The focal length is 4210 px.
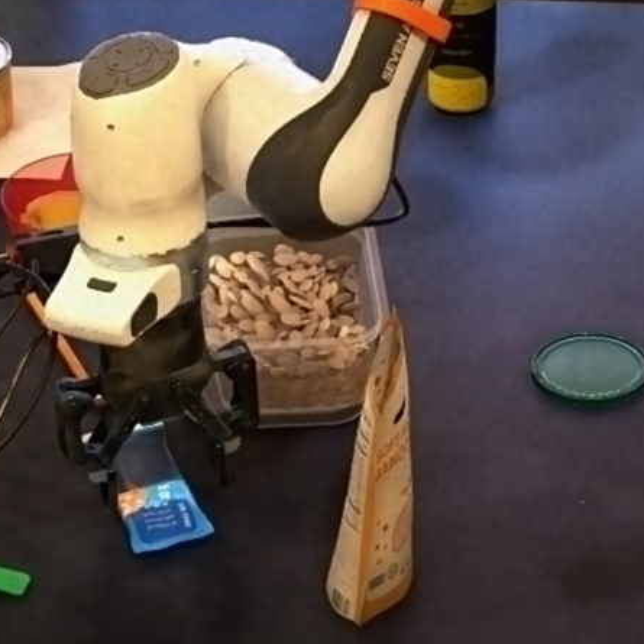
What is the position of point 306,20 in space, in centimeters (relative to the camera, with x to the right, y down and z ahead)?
(-1.3, -25.4, 356.1)

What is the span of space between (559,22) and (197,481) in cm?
71.0

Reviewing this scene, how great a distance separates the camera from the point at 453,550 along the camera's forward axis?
293.8 centimetres

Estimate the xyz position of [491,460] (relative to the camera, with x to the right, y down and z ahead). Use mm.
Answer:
(122, 100, 3026)

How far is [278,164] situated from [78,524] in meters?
0.355

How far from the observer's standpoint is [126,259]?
2.819m

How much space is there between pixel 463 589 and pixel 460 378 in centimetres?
25.7

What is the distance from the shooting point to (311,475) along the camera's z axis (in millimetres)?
3016

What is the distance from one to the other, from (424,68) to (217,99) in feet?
0.461

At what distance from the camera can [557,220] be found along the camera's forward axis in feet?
10.797

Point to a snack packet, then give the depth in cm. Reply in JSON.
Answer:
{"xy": [366, 560], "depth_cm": 283.1}

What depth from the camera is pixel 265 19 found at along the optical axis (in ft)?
11.695

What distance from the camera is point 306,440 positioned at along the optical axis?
305.2 centimetres

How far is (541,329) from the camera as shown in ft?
10.385

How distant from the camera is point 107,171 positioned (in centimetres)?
278.6
